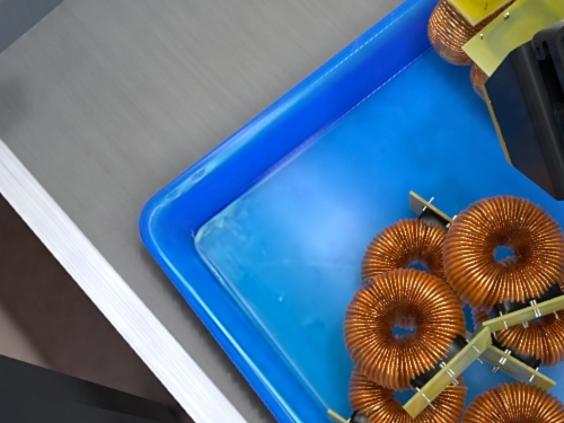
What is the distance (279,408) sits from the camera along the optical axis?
1.294ft

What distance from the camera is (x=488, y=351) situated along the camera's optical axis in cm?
39.2

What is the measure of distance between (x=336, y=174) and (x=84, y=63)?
0.164 m

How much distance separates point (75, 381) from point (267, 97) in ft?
1.487

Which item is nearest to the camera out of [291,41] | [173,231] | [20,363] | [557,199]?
[557,199]

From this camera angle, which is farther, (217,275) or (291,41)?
(291,41)

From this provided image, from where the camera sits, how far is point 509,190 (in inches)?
17.23

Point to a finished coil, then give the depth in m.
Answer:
(538, 290), 0.366 m

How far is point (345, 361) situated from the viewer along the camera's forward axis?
1.385 ft

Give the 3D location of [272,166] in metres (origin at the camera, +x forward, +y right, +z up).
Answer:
(0.458, -0.005, 0.024)

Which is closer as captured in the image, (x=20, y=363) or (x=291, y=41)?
(x=291, y=41)

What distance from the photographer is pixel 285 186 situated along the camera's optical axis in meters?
0.455

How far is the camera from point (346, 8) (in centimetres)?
48.5

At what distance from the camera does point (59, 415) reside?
74.9 cm

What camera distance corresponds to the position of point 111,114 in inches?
19.07

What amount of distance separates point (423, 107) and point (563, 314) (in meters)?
0.136

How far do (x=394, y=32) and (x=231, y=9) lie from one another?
0.101 meters

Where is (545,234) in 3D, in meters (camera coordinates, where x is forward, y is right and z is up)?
(0.373, 0.117, -0.010)
